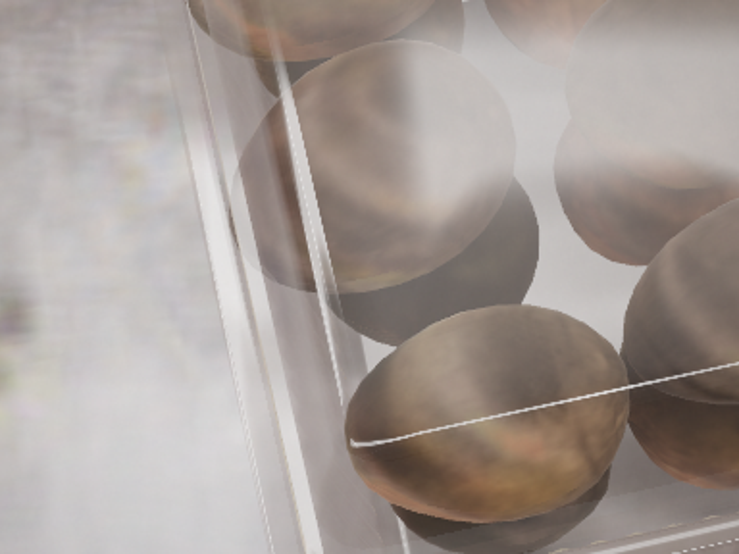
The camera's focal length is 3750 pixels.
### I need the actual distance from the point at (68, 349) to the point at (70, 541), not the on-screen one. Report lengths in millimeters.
37

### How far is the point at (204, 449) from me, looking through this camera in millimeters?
638

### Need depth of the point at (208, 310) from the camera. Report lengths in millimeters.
652

